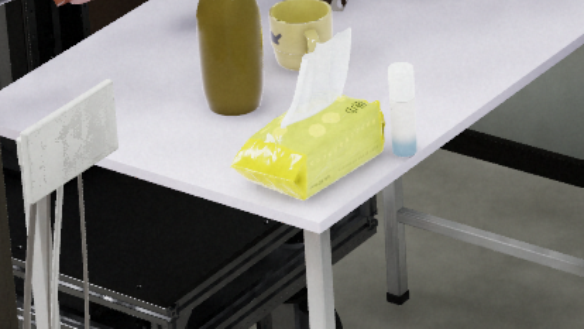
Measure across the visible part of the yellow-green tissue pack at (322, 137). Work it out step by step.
Actual size ≈ 19.3 cm
Opposite edges: (252, 181), (380, 103)
Apparent size = √((380 - 252)² + (181 - 103)²) = 150 px
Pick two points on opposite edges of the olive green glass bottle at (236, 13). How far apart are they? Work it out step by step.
Actual size ≈ 8.2 cm
Opposite edges: (196, 15), (259, 12)
Apparent size = √((259 - 196)² + (15 - 12)²) = 63 px
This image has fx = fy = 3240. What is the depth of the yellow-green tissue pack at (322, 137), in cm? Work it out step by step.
Depth = focal length × actual size / apparent size = 3240 × 19.3 / 150 = 416.9 cm
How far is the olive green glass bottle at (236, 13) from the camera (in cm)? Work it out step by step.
Depth = focal length × actual size / apparent size = 3240 × 8.2 / 63 = 421.7 cm
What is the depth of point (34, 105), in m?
4.313
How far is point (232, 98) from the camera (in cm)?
421.9
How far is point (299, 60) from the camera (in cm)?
433.0
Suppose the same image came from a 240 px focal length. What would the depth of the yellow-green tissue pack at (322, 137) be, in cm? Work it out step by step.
Depth = focal length × actual size / apparent size = 240 × 19.3 / 150 = 30.9 cm
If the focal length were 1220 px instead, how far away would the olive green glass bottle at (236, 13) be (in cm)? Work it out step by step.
Depth = focal length × actual size / apparent size = 1220 × 8.2 / 63 = 158.8 cm
